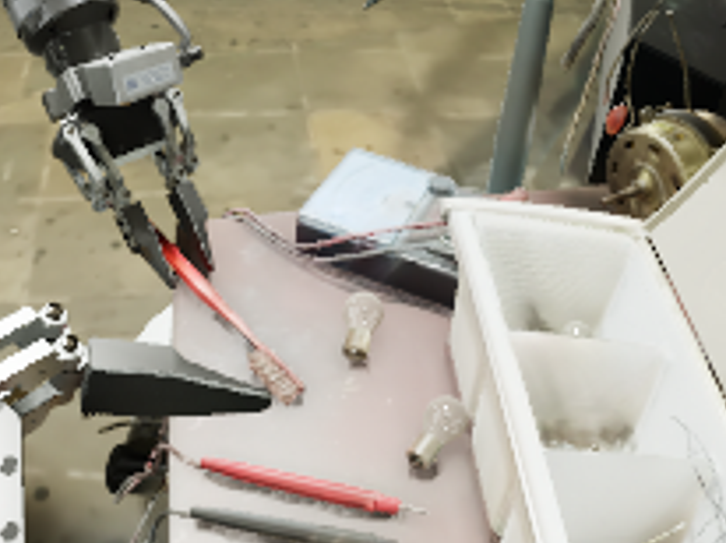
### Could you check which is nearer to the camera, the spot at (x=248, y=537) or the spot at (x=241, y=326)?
the spot at (x=248, y=537)

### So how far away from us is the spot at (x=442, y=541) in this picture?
0.463 meters

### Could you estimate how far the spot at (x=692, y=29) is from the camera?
1.476 meters

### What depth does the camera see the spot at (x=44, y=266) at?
1.335 meters

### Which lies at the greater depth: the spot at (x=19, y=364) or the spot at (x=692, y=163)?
the spot at (x=692, y=163)

